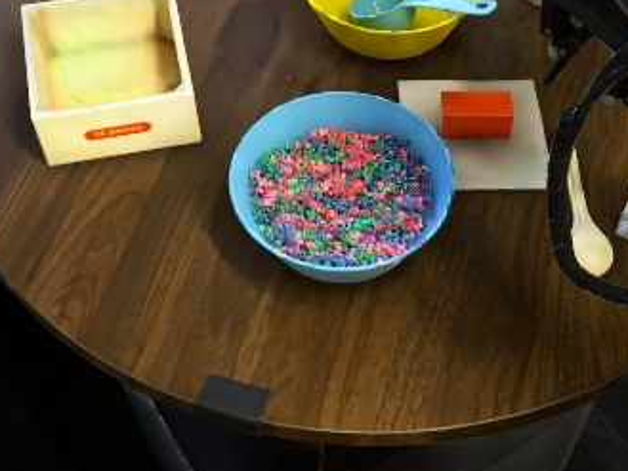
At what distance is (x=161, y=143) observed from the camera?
0.986 metres

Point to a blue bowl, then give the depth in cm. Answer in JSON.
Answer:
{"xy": [399, 124], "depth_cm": 93.2}

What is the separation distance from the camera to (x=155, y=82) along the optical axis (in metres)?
1.027

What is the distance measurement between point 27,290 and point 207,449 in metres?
0.424

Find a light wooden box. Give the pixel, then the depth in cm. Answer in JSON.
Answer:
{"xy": [136, 73], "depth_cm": 103.4}

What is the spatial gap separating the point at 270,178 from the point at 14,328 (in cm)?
125.8

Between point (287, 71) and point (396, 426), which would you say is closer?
point (396, 426)

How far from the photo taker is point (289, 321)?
2.923 feet

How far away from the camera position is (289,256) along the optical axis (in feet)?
2.773

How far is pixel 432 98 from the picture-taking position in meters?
1.016

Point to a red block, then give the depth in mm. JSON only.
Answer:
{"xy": [493, 107], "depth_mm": 966}

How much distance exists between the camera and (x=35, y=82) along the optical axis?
0.955 meters

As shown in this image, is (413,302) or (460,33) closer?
(413,302)

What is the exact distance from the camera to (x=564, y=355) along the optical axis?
86.8 centimetres

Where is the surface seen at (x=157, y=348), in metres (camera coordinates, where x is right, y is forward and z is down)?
(-0.120, 0.880, 0.087)

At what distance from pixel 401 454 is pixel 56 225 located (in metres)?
0.547

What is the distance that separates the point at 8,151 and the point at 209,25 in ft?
0.724

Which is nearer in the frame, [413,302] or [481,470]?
[413,302]

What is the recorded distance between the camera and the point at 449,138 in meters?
0.985

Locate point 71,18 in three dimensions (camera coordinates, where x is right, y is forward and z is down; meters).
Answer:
(-0.212, 1.021, -0.190)
